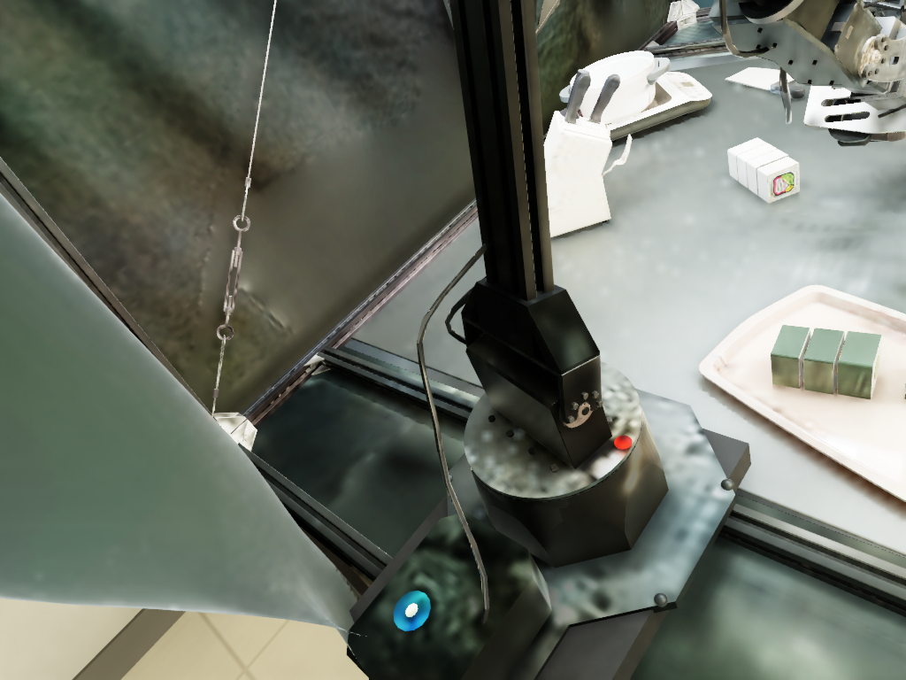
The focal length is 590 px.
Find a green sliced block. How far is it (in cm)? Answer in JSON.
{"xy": [863, 364], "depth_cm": 43.2}
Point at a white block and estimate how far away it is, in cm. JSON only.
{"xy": [771, 189], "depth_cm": 66.5}
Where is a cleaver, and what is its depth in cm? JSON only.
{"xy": [753, 79], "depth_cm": 91.1}
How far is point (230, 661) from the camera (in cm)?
139.1
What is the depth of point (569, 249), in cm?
75.8
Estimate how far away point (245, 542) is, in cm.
31.0
